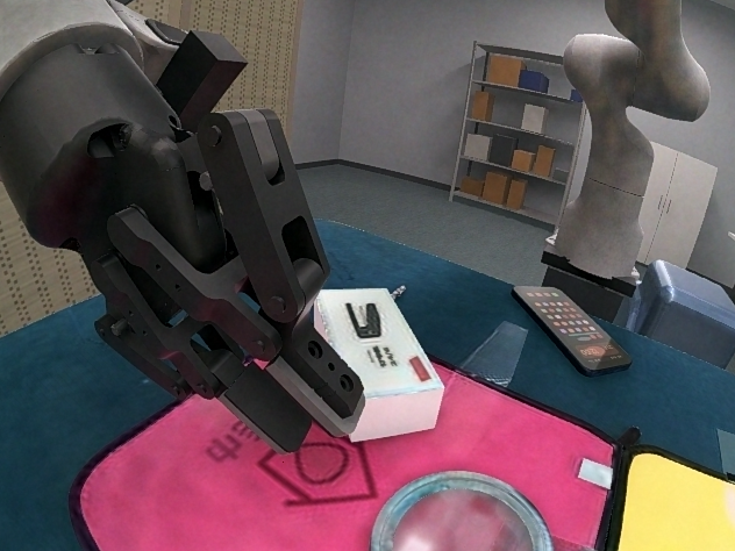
Operator: What's the camera depth reading for the black rectangular slab located at column 590, row 353? Use centimeters. Roughly is fine.
Robot: about 32 cm
Operator: What's the depth of the spot at column 593, row 270 in this frame? Use centimeters. Roughly is fine.
Robot: about 51 cm
Operator: Estimate how far from the lens the spot at column 205, row 199 is. Use centimeters. Roughly is fine.
Robot: about 11 cm
Operator: Which object has the greater depth, the spot at column 542, row 469 or the spot at column 461, row 291?
Robot: the spot at column 461, row 291
